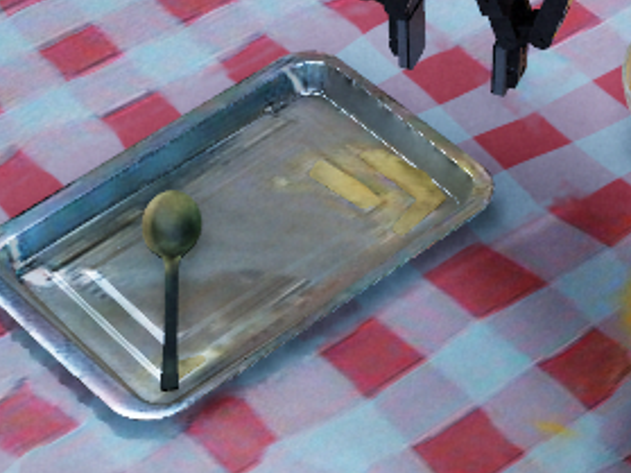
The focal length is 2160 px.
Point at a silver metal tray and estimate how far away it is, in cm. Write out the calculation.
Location: (347, 191)
Opposite edges: (44, 348), (408, 109)
Apparent span = sqrt((408 - 44)**2 + (348 - 109)**2) = 435 px
True span ~ 25.4 cm
Depth = focal length * true span / apparent span = 2160 * 25.4 / 435 = 126.1 cm
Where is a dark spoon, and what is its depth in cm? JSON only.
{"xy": [184, 227], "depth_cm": 121.4}
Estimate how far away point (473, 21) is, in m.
1.346
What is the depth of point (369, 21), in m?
1.353
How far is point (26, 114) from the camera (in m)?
1.310
